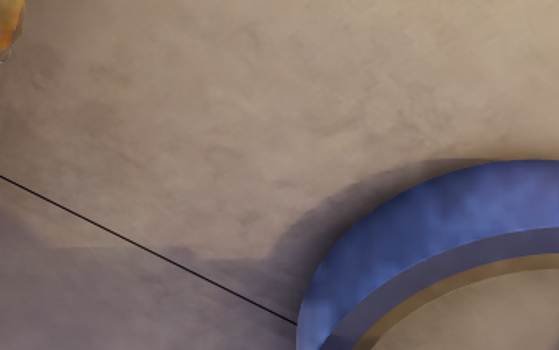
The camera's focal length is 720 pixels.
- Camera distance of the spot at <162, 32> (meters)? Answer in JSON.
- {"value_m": 0.132}
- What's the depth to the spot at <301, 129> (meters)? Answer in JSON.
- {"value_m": 0.141}
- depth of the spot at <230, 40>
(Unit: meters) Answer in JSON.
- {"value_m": 0.133}
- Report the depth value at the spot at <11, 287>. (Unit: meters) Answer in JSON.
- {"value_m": 0.161}
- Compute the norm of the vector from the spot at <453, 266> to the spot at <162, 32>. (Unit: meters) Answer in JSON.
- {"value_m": 0.067}
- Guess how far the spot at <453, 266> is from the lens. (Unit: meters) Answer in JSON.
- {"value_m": 0.125}
